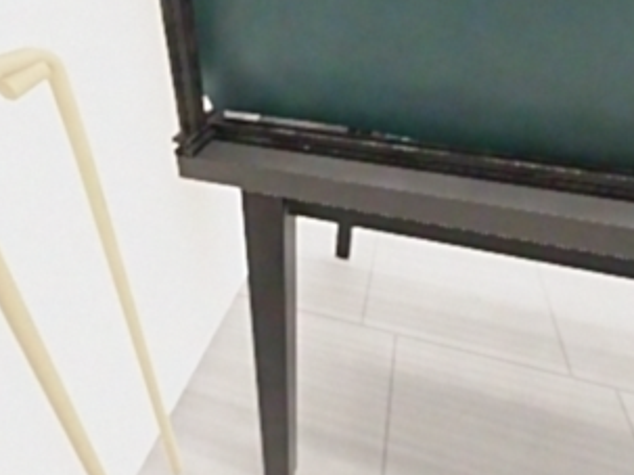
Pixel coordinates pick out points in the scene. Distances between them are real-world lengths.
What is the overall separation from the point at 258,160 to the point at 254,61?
88 mm

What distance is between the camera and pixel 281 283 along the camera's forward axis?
485mm

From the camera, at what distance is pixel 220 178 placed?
1.175ft

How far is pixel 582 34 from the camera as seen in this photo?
239mm

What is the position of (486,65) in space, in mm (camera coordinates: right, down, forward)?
(123, -130, 267)

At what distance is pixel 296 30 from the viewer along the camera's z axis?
279mm

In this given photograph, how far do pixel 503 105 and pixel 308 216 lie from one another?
21.8cm

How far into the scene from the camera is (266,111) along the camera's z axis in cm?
36.2

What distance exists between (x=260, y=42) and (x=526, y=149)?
0.24m

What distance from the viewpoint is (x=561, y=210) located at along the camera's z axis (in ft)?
1.00

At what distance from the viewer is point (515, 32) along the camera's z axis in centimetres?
24.7

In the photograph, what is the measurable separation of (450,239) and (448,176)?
82mm

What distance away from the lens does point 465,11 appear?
0.24 m

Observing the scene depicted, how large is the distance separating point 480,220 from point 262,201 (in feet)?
0.69

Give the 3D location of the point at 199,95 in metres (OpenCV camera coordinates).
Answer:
(-0.108, -0.134, 0.328)

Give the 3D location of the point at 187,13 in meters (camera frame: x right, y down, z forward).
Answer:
(-0.109, -0.188, 0.282)

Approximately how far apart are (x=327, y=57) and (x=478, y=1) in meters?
0.12

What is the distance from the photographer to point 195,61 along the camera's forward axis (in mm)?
307
